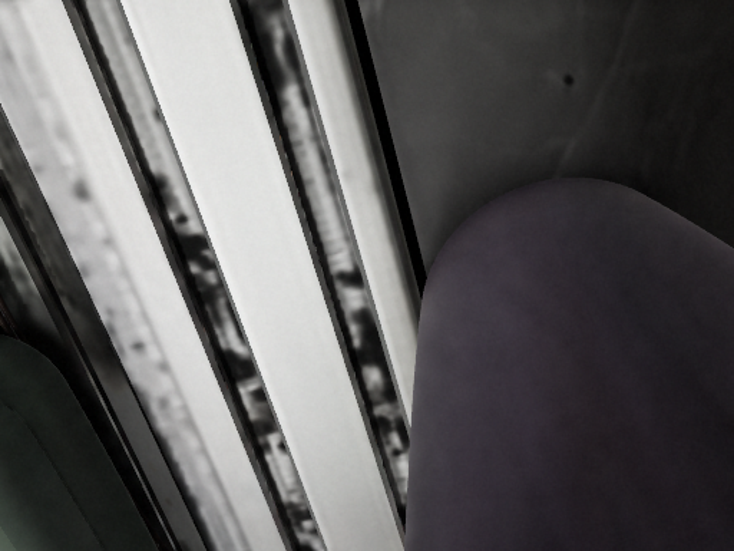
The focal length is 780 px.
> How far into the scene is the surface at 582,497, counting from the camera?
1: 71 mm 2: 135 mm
1: 71 mm
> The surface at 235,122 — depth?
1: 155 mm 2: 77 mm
1: 155 mm
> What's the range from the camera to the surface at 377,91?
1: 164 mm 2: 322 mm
1: 164 mm
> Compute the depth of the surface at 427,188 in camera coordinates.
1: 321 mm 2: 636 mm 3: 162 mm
3: 162 mm
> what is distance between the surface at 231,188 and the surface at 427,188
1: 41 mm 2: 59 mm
1: 41 mm
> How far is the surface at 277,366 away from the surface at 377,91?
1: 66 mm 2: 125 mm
1: 66 mm
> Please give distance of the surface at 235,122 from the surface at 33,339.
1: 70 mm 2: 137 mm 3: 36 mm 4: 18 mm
1: 70 mm
